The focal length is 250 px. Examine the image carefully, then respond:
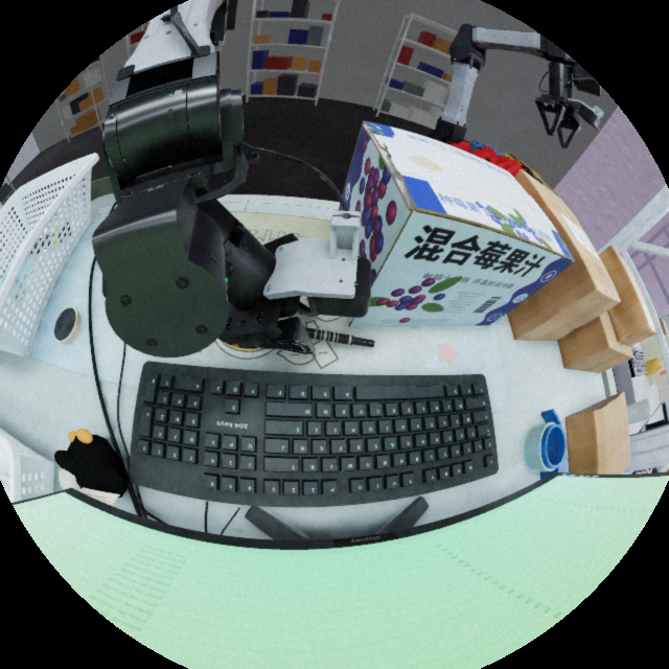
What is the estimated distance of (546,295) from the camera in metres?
0.302

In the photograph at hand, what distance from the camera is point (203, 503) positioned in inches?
8.03

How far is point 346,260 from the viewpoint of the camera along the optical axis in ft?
0.576

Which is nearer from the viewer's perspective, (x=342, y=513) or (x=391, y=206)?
(x=391, y=206)

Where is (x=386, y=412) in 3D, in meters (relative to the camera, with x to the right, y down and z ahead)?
(0.057, 0.085, 0.263)

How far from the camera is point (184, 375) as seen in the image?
24.2 centimetres

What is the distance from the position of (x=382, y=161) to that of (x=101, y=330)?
15.93 inches

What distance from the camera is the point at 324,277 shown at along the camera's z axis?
169 mm

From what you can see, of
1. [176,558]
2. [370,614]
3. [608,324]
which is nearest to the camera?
[370,614]

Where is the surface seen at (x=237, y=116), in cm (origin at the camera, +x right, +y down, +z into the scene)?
(-5.5, -12.3, 9.7)

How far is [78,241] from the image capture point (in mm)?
291

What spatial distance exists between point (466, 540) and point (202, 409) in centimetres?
27.0

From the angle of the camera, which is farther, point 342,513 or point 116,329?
point 342,513

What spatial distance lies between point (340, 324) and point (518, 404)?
32.3cm

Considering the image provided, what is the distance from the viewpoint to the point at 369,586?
8.8 centimetres

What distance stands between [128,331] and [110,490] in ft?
0.700

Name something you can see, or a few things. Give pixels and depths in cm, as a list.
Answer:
- brown parcel box [599,336]: 29.6 cm
- black pen [322,336]: 29.3 cm
- white plastic basket [61,254]: 24.9 cm
- black keyboard [213,452]: 21.1 cm
- cardboard case [443,266]: 21.0 cm
- penguin plush [99,473]: 14.7 cm

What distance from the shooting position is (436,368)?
0.320 m
